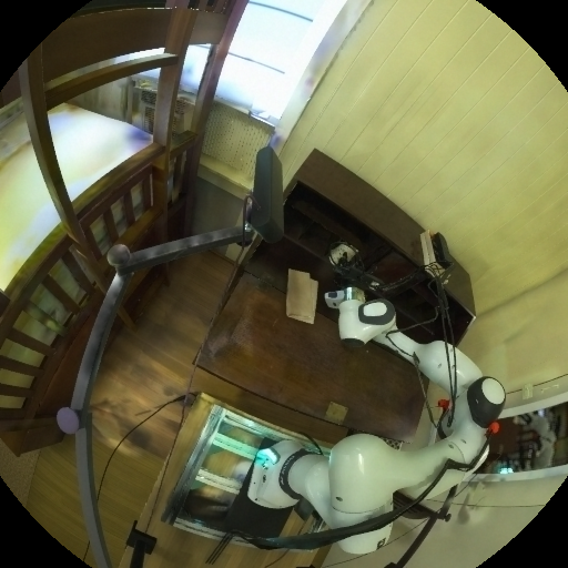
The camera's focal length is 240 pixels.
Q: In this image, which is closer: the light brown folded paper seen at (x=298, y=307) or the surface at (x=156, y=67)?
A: the surface at (x=156, y=67)
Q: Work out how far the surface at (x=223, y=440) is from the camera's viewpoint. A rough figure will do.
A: roughly 54 centimeters
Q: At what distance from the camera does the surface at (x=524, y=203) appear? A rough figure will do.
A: roughly 59 centimeters
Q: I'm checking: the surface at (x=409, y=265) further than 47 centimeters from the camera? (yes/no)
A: yes
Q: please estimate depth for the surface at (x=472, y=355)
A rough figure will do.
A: roughly 111 centimeters
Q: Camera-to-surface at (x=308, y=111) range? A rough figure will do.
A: roughly 73 centimeters
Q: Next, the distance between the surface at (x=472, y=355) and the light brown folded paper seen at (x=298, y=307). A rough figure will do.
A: roughly 124 centimeters
